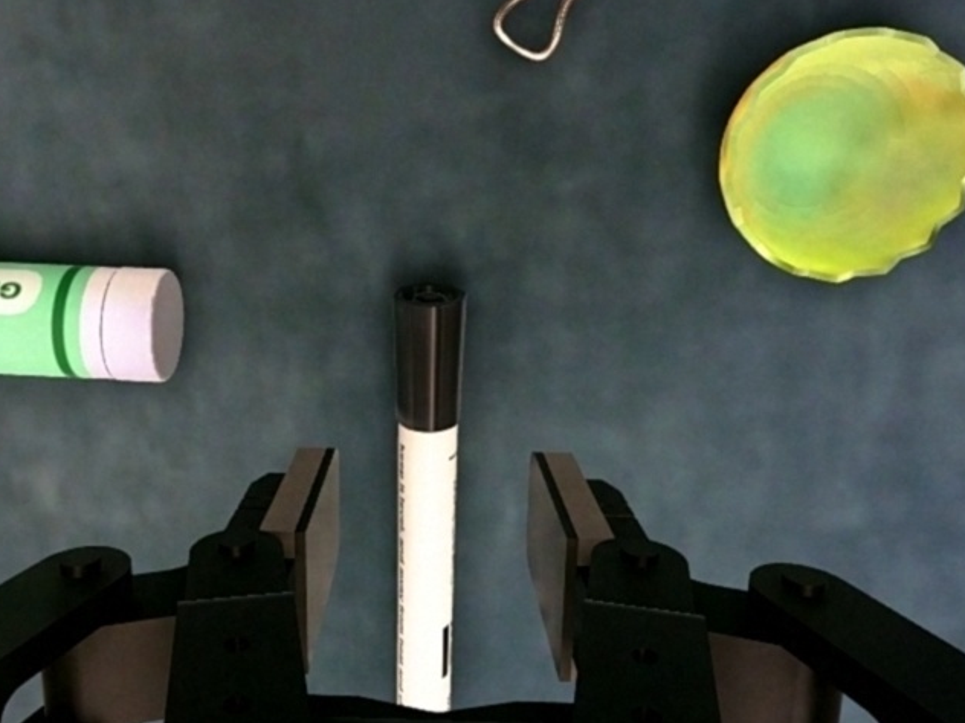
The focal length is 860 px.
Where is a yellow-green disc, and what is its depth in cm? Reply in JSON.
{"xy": [860, 170], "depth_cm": 18.2}
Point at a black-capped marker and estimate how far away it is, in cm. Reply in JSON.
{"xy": [420, 668], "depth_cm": 22.0}
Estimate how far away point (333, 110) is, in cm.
18.6
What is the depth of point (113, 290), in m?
0.18
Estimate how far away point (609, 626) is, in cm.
8.6
